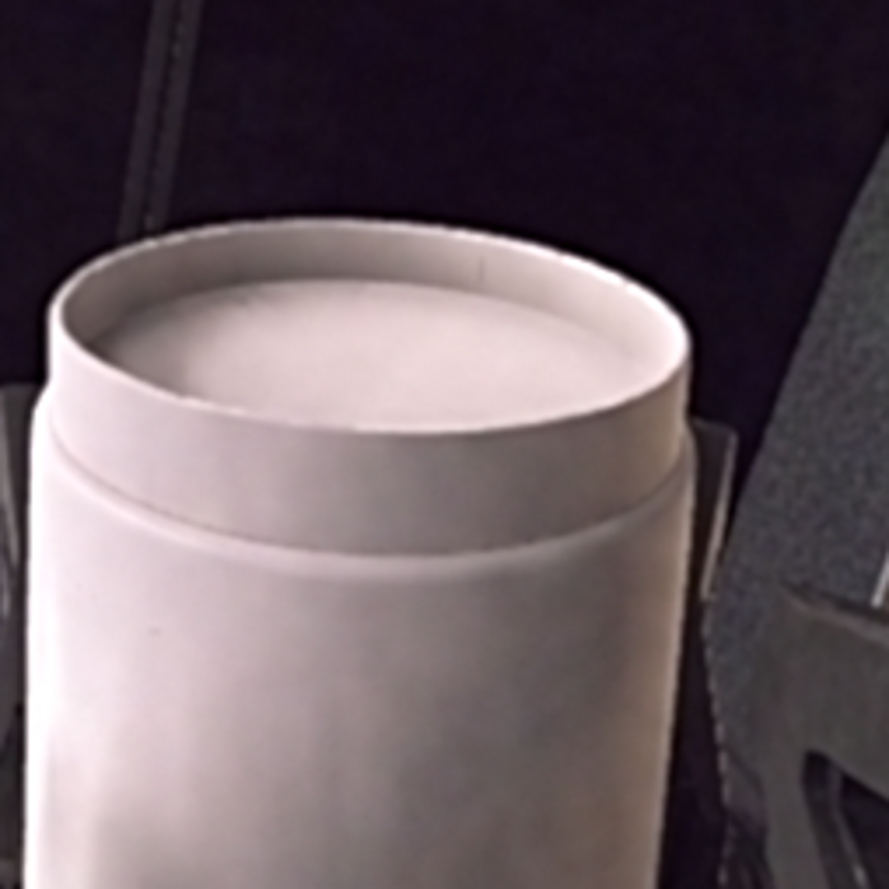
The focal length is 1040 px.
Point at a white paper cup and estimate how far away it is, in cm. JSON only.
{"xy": [253, 509], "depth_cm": 7.7}
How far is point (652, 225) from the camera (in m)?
1.63
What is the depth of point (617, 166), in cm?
159.7
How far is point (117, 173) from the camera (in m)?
1.43
